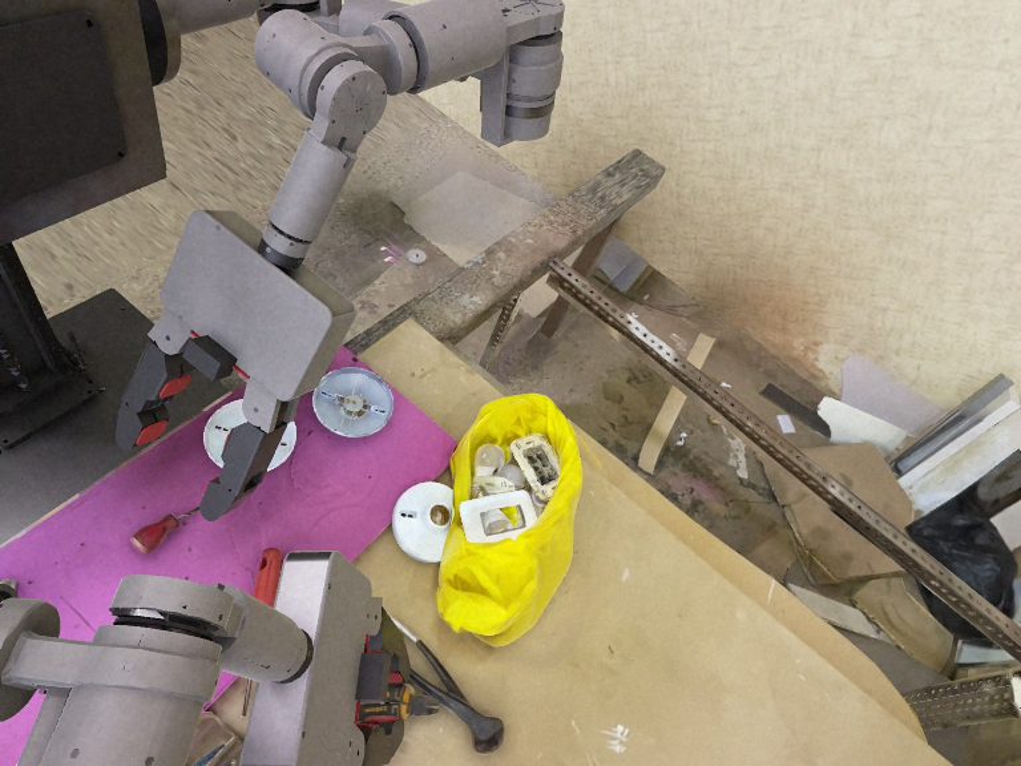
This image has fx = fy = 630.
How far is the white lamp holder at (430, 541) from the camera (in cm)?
89.2
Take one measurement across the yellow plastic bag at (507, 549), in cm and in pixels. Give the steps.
Actual size ≈ 36.5 cm
Edge pixels: (497, 646), (524, 393)
Apparent size = √((524 - 497)² + (646 - 393)²) = 254 px
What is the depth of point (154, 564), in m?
0.76
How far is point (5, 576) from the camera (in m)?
0.71
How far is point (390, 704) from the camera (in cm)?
74.9
